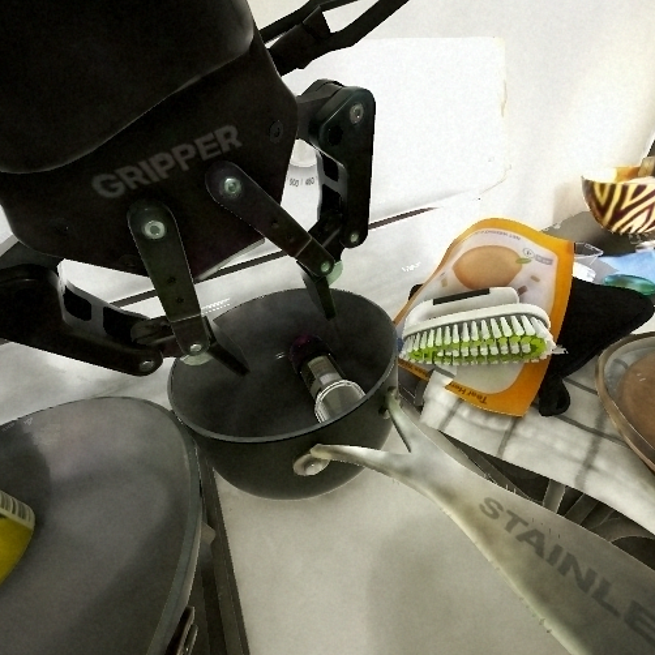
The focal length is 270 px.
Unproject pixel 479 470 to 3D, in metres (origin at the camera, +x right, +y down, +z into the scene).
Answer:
(0.107, 0.100, 0.192)

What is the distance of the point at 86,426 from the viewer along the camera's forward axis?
18.9cm

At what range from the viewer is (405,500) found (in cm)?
18.2

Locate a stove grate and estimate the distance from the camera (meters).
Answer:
[217,555], 0.168 meters

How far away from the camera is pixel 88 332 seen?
0.307 ft

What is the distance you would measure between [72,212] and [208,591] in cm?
22.0

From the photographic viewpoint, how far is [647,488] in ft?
0.438

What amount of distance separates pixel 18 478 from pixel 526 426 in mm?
326

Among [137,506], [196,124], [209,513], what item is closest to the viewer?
[196,124]

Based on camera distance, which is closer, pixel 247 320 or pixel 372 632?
pixel 372 632

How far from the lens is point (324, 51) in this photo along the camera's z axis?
0.349 feet

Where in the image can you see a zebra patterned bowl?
(616, 208)

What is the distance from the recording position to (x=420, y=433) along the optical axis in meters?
0.117

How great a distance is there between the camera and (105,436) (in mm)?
189

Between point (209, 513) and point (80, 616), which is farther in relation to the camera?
point (209, 513)

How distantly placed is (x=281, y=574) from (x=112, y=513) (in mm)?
105

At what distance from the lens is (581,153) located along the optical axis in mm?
890

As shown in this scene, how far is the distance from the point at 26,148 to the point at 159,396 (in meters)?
0.286

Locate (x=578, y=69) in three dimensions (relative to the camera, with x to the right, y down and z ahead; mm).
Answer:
(669, -688, 708)
